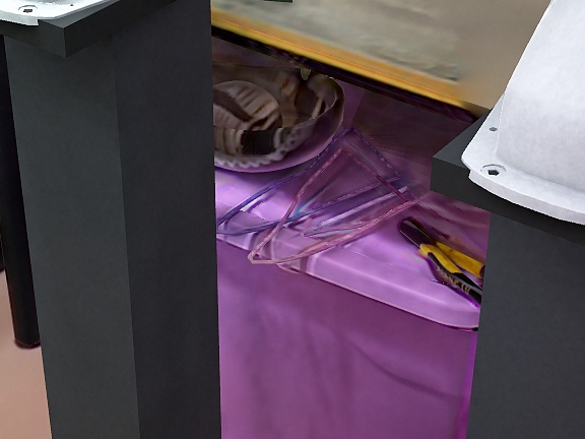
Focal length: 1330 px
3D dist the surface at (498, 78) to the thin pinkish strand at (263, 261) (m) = 0.37
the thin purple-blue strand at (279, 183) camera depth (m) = 1.65
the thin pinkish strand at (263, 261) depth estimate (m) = 1.49
